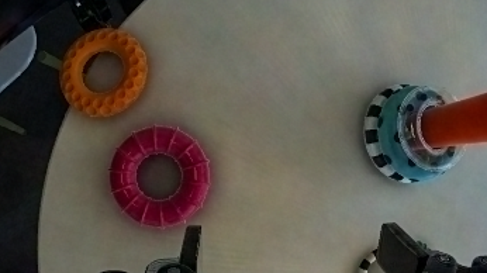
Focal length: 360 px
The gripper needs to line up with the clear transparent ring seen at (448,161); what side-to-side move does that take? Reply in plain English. Roughly 17.4 centimeters right for the clear transparent ring seen at (448,161).
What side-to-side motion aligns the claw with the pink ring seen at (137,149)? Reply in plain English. Just about 10.9 centimeters left.
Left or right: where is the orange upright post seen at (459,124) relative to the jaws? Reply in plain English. Right!
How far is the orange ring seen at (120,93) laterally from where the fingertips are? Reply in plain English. Probably 12.7 centimeters left.
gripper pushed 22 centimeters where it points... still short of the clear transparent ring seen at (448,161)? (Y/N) N
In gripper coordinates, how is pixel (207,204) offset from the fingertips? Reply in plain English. In the end effector's own frame, reaching pixel (207,204) takes a move of 4.8 centimeters left, 5.0 centimeters down and 16.1 centimeters forward.
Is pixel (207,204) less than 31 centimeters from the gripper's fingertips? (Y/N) Y
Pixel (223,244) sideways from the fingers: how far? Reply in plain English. 3.4 centimeters left to line up with pixel (223,244).
